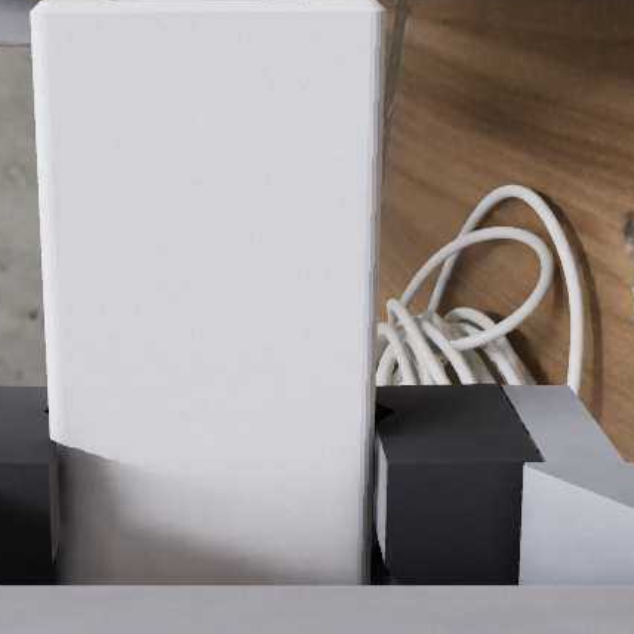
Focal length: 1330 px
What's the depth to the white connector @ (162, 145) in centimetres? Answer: 7.8
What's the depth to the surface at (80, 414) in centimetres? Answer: 8.3
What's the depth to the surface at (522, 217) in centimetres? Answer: 52.2
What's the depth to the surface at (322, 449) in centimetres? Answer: 8.5
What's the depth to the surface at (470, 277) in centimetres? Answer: 56.9
